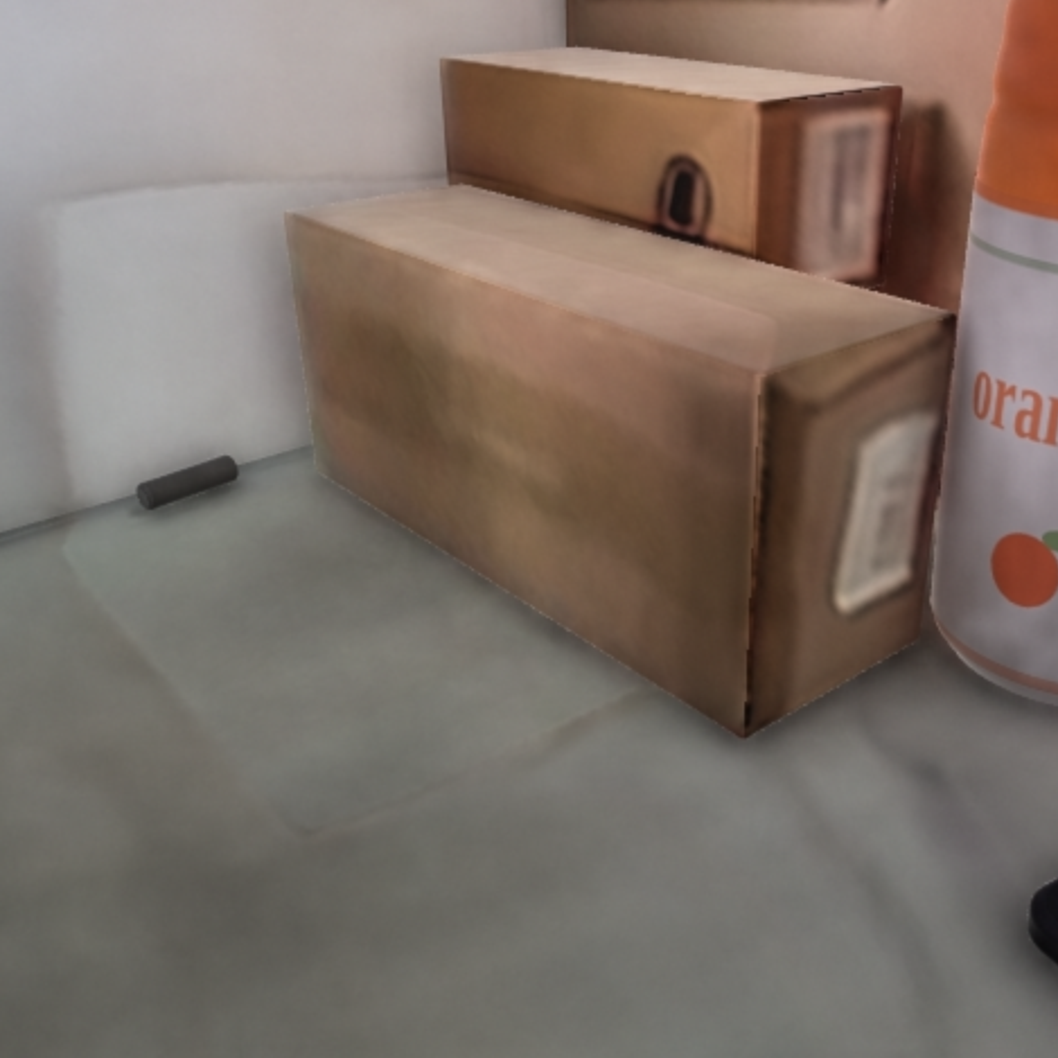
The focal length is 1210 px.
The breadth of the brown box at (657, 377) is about 14cm.
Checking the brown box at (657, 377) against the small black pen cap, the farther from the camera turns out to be the small black pen cap.
